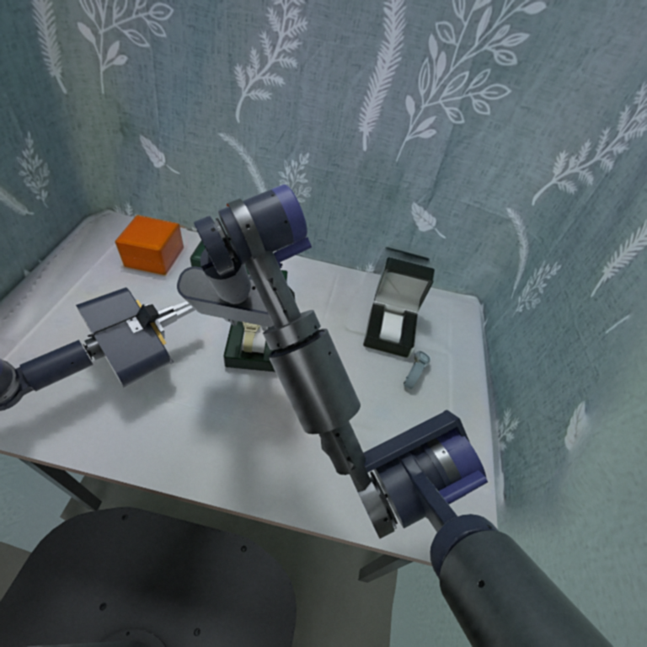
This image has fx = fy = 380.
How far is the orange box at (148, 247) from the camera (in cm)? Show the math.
Physical size ≈ 12.5 cm
Edge pixels: (143, 271), (155, 218)
Size in the image = √((155 − 143)² + (271 − 218)²) = 54 px
Depth = focal length × physical size / size in the image = 380 × 12.5 / 54 = 88.0 cm
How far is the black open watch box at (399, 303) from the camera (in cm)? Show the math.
Physical size ≈ 19.5 cm
Edge pixels: (385, 352), (411, 262)
Size in the image = √((411 − 385)² + (352 − 262)²) = 94 px
Depth = focal length × physical size / size in the image = 380 × 19.5 / 94 = 78.8 cm
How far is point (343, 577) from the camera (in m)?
1.183
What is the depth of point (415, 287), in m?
0.846
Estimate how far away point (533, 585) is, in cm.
26.5
